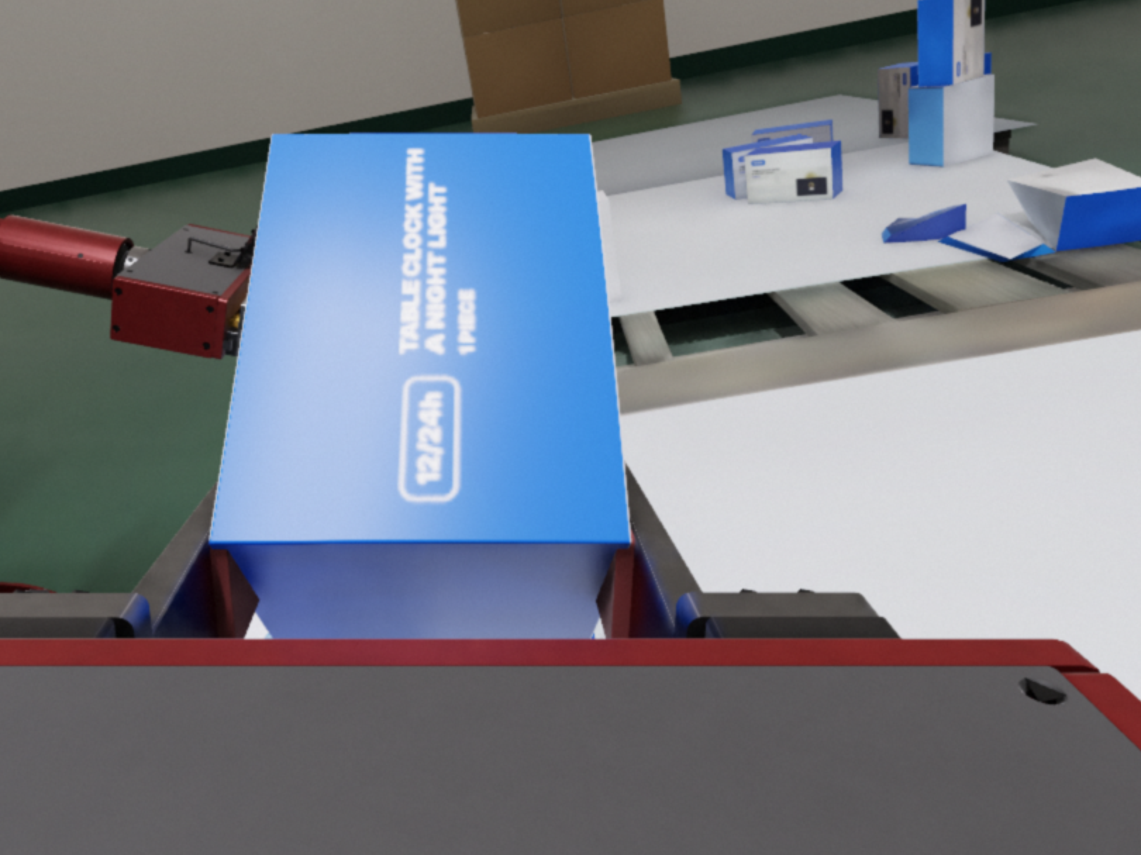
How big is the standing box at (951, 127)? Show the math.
Actual span ≈ 15.0 cm
Edges: (951, 84), (951, 164)
Span in pixels = 164 - 84 = 80 px
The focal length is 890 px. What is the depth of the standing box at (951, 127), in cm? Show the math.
Depth = focal length × actual span / span in pixels = 890 × 15.0 / 80 = 166.9 cm
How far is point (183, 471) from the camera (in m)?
1.303
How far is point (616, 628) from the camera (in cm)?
15.7
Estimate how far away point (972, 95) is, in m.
1.723
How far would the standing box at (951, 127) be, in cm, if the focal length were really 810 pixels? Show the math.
Depth = focal length × actual span / span in pixels = 810 × 15.0 / 80 = 151.9 cm
